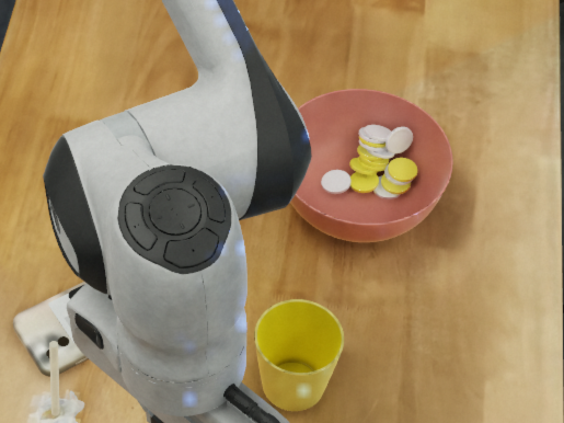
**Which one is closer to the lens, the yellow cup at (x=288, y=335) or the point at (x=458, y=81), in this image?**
The yellow cup at (x=288, y=335).

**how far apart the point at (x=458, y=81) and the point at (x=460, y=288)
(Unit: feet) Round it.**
Roughly 1 foot.

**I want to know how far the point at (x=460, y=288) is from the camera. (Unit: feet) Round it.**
Roughly 5 feet.

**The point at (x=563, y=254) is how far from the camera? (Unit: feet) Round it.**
Roughly 8 feet.

